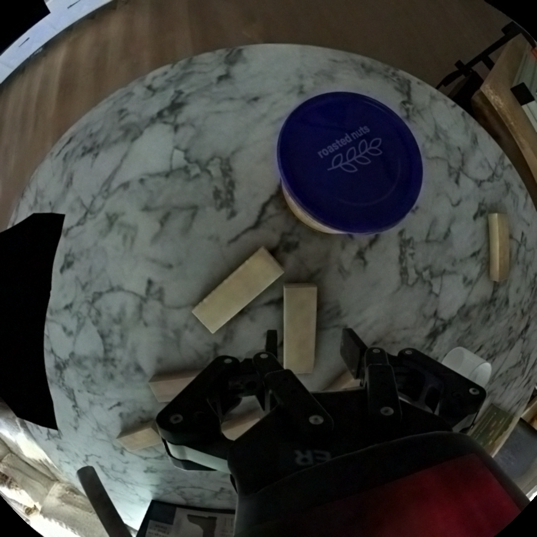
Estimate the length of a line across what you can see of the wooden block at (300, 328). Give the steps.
Physical size ~ 2.6 cm
Endpoints: (283, 328), (316, 328)
Size in pixels = 316 - 283 = 33 px
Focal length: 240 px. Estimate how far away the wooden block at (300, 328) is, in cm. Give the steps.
Depth = focal length * physical size / size in pixels = 240 * 2.6 / 33 = 18.9 cm
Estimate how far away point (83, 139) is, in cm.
17.3
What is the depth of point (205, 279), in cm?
19.3
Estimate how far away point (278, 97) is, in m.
0.173
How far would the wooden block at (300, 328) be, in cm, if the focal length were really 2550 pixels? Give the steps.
Depth = focal length * physical size / size in pixels = 2550 * 2.6 / 33 = 200.9 cm
